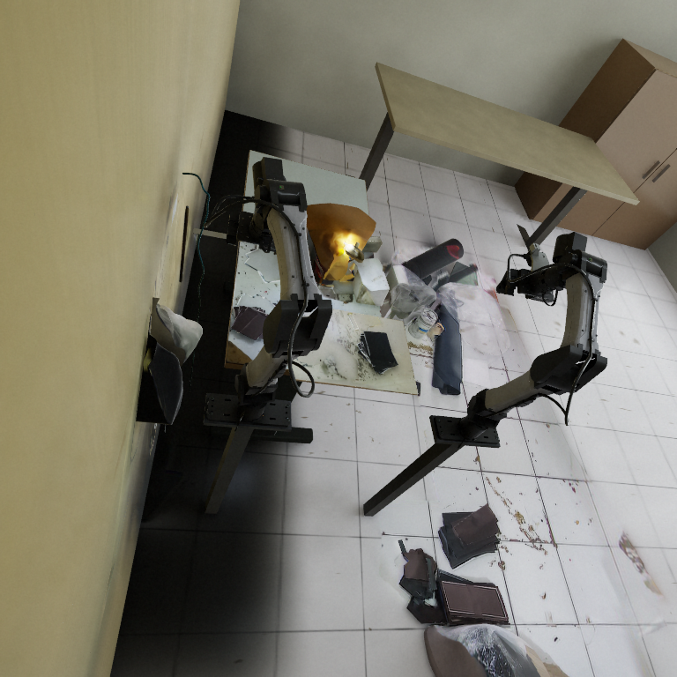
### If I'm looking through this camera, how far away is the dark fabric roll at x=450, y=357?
approximately 244.0 cm

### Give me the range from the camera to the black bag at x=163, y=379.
approximately 88.9 cm

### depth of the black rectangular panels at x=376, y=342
approximately 138.8 cm

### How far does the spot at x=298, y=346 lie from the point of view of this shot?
approximately 81.5 cm

